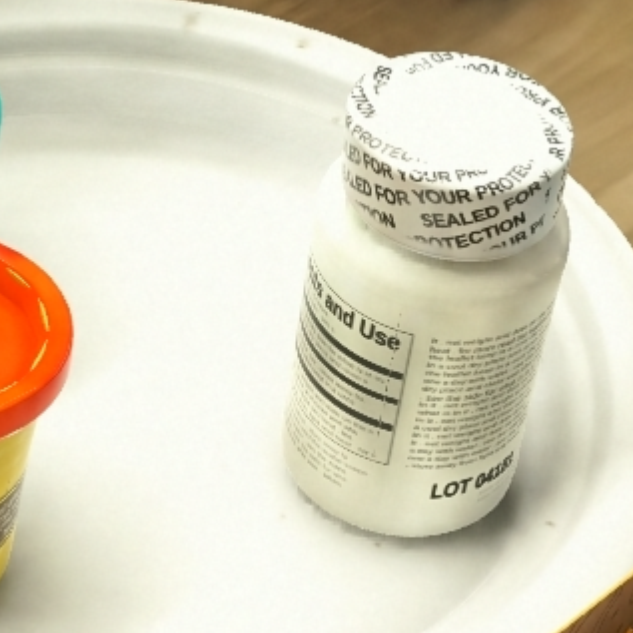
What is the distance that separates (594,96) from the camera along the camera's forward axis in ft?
2.077

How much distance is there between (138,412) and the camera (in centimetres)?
53.5

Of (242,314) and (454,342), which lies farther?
(242,314)

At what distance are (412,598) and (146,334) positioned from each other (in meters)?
0.082

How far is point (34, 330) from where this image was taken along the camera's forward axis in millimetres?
475

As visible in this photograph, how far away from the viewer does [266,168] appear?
595 mm

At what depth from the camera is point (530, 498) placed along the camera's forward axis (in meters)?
0.525

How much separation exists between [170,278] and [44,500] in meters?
0.069

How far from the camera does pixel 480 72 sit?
19.28 inches

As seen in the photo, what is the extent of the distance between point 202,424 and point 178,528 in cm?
2.8

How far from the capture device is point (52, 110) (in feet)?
1.947

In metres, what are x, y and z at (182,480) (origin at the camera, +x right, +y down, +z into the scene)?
(-0.025, 0.031, 0.523)

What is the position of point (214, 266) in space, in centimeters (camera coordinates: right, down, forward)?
(-2.1, -1.0, 57.0)

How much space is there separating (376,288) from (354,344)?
0.015m

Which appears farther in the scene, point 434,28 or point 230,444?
point 434,28

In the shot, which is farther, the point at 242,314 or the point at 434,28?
the point at 434,28

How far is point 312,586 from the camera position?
0.508 metres
